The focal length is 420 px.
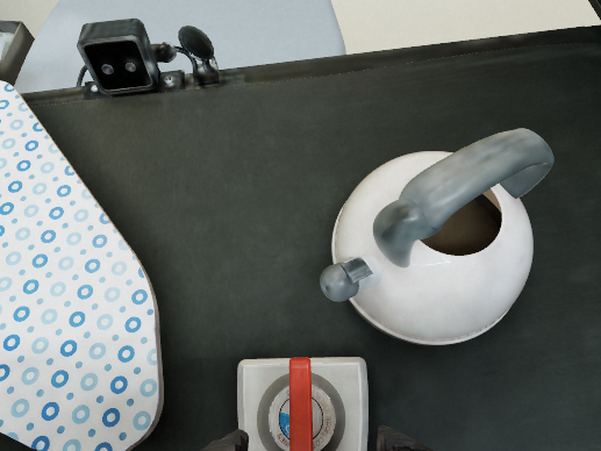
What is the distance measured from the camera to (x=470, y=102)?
343 millimetres

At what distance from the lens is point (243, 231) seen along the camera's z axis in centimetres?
29.9

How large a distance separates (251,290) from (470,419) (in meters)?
0.155

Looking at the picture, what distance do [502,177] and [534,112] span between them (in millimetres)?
205

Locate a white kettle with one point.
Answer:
(459, 222)

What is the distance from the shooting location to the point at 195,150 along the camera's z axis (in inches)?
12.93

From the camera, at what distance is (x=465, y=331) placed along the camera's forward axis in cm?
23.7

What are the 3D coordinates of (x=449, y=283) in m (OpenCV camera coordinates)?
(0.077, 0.030, 0.216)

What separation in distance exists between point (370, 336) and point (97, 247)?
179 mm

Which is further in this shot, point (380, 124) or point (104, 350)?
point (380, 124)

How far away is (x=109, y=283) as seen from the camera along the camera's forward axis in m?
0.248

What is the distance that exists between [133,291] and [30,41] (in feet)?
3.407

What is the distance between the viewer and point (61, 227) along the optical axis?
26.4 centimetres

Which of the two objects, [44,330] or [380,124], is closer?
[44,330]

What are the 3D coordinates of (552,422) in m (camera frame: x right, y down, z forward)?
(0.149, 0.116, 0.244)

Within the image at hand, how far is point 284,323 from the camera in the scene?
0.271 metres

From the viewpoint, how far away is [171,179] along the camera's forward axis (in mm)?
318

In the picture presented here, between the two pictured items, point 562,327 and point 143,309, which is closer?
point 143,309
